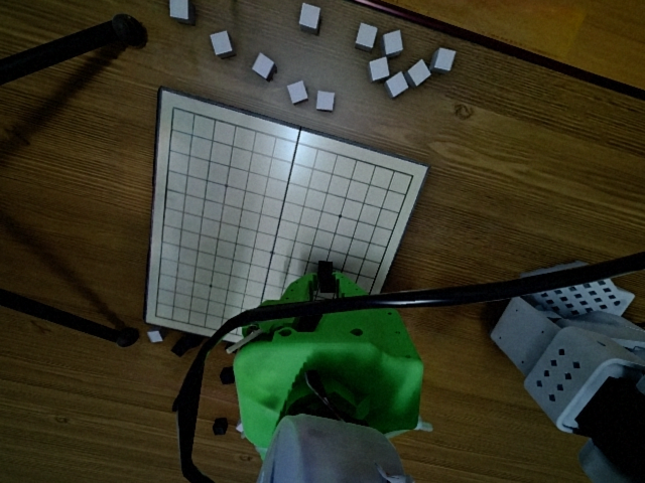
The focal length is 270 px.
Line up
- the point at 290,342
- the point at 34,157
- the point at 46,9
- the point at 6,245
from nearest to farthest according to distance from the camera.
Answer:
the point at 290,342 → the point at 46,9 → the point at 34,157 → the point at 6,245

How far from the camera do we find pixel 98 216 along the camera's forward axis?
0.722 ft

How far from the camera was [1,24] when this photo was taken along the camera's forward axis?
179 millimetres

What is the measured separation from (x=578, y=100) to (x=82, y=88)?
34.7cm

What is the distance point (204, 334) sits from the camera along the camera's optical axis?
9.34 inches

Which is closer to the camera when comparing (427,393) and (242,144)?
(242,144)

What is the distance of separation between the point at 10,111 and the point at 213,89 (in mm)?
148

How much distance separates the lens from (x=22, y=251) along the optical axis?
23.0 cm

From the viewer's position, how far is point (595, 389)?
5.63 inches

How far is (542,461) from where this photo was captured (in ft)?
1.010

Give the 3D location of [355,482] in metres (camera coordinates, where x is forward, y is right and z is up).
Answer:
(0.049, 0.006, -0.044)

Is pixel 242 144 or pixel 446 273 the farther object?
pixel 446 273

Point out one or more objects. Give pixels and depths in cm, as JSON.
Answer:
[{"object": "white cube", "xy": [391, 46], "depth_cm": 17.2}]

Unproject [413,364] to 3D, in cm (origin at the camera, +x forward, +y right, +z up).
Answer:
(9.0, 3.0, -4.1)

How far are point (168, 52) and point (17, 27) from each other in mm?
98

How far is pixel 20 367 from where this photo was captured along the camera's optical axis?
27.1 centimetres

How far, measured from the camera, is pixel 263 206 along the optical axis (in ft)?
0.657

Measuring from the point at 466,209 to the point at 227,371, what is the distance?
259mm
